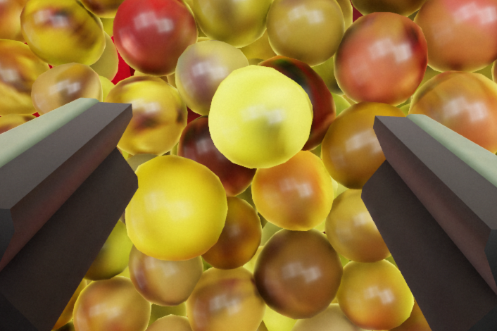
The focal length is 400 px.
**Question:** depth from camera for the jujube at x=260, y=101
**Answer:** 11.9 centimetres.

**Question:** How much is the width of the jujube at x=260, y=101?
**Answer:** 3.3 centimetres.

